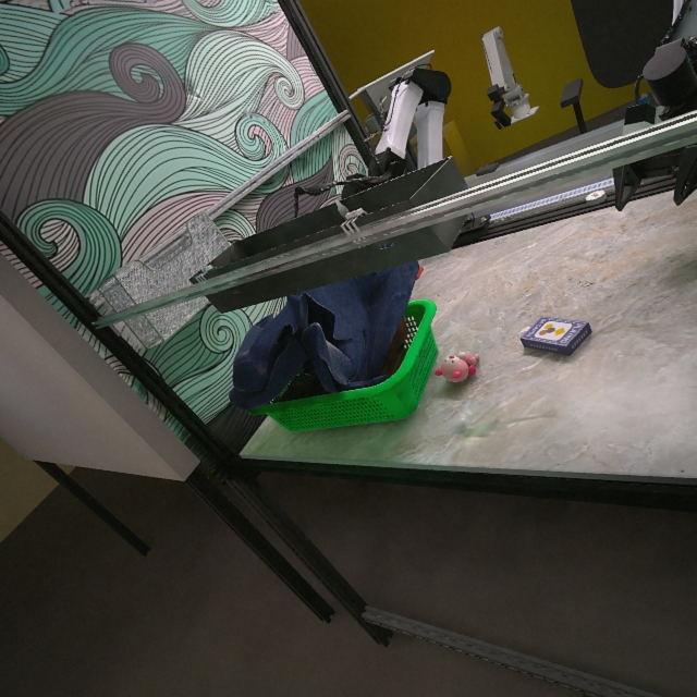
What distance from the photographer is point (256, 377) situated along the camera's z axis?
0.898 m

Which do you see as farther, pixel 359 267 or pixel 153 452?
pixel 153 452

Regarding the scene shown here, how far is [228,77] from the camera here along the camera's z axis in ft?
4.200

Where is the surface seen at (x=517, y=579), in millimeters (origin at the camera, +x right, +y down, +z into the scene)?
(451, 616, 1373)

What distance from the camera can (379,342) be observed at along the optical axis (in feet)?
2.930

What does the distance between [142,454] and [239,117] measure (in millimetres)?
878

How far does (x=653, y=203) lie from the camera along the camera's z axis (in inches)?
39.85

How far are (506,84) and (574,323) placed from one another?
1.230 metres

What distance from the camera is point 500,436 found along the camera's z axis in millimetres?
735

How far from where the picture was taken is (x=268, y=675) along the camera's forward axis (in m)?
1.539

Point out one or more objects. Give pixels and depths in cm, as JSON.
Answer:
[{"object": "green plastic basket", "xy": [403, 391], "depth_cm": 84.7}, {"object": "blue card deck box", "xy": [554, 341], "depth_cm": 80.5}]

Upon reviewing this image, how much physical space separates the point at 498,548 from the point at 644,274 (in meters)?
0.934

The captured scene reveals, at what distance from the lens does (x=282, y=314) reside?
0.959 m

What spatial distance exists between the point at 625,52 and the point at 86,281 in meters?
2.387

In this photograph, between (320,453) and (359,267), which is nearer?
(359,267)

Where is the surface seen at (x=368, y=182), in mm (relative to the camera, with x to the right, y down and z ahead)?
(46, -381, 1184)

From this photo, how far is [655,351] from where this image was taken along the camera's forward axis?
71.0 cm

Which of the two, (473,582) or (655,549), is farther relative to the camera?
(473,582)
